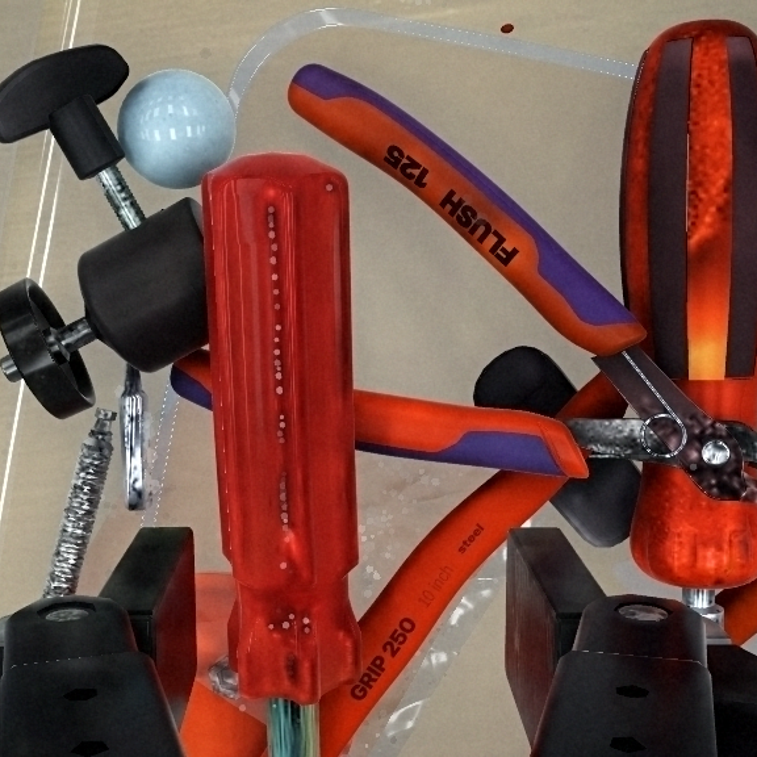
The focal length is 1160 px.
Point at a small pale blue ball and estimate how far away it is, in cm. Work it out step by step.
Position in the image: (153, 124)
Edges: (176, 69), (176, 188)
Size in the image = 188 − 69 = 119 px
Actual size ≈ 2.4 cm
Distance = focal length × actual size ÷ size in the image = 1160 × 2.4 ÷ 119 = 23.4 cm
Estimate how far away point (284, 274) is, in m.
0.206
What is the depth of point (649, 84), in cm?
22.9
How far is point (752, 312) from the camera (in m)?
0.225
